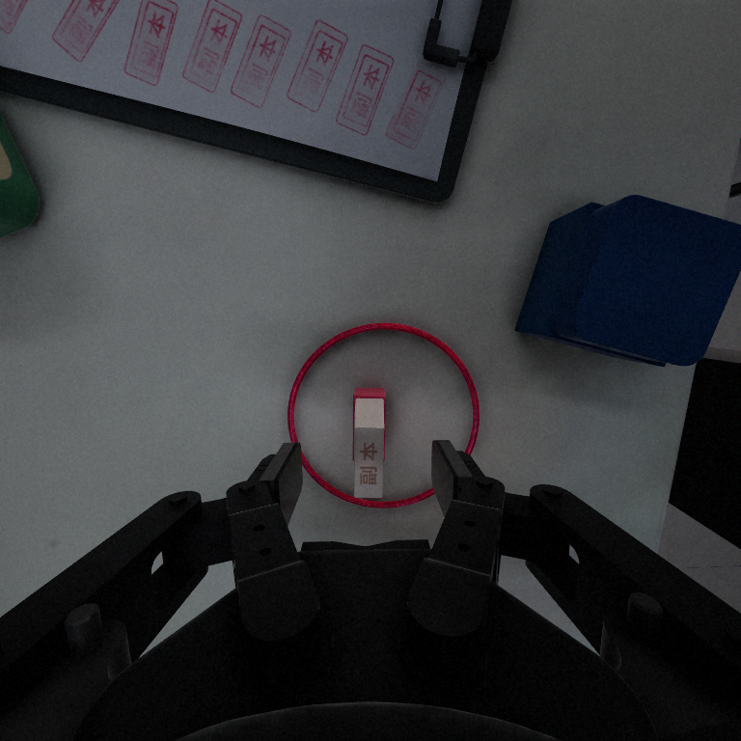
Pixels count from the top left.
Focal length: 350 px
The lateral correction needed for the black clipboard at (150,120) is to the left.
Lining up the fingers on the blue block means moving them 0.102 m right and 0.072 m up.
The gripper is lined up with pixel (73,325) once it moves 0.171 m left and 0.057 m up.
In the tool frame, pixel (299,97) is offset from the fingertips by 0.034 m left, 0.172 m up and 0.057 m forward.
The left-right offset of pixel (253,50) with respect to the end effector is 0.056 m left.
